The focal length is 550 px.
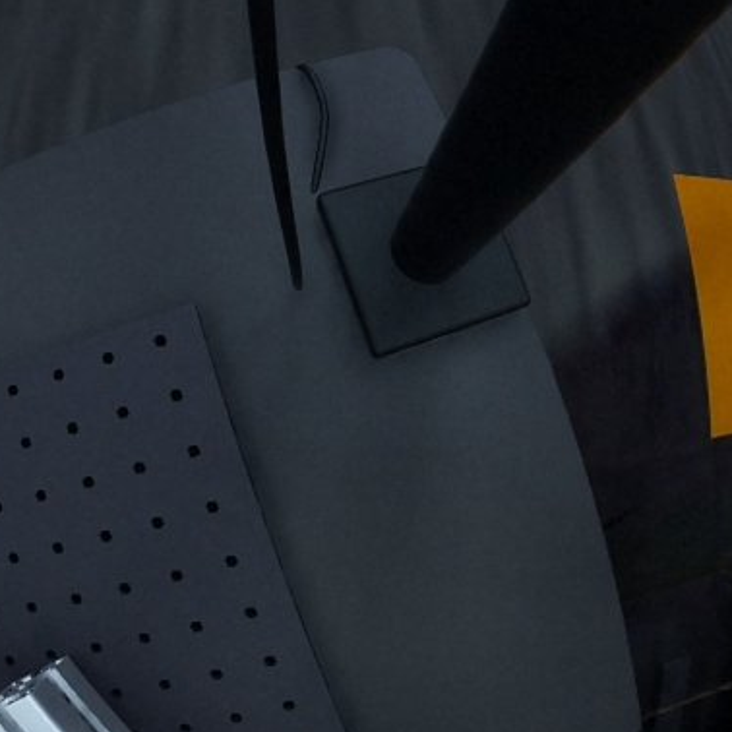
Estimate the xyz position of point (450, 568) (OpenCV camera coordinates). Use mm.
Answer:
(40, 94, 242)

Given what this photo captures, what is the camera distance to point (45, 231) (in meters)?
0.233

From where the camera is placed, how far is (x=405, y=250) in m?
0.215

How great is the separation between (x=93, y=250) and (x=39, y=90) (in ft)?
3.544

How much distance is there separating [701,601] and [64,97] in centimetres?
182.2

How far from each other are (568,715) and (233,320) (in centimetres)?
27.1

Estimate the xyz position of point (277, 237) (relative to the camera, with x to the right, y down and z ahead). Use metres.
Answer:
(-0.041, -0.060, 0.247)

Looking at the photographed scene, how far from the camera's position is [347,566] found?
0.236 m

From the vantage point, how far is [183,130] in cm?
24.6

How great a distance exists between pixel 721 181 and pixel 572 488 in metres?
1.300

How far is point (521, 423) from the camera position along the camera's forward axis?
25.2 cm

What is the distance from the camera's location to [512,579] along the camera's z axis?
245 millimetres

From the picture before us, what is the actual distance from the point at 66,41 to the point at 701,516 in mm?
1804

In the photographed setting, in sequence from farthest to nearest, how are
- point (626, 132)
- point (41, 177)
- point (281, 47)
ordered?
1. point (626, 132)
2. point (281, 47)
3. point (41, 177)

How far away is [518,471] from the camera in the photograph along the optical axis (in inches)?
9.84

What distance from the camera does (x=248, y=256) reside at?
24.5cm

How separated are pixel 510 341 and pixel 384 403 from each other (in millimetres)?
68

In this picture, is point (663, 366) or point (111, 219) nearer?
point (111, 219)

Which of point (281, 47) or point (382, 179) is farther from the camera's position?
point (281, 47)

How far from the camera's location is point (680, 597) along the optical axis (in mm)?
1021

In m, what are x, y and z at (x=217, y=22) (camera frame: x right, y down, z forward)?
(-0.318, -0.763, 1.015)

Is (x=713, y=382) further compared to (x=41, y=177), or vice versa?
(x=713, y=382)

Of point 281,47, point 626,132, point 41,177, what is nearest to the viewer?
point 41,177
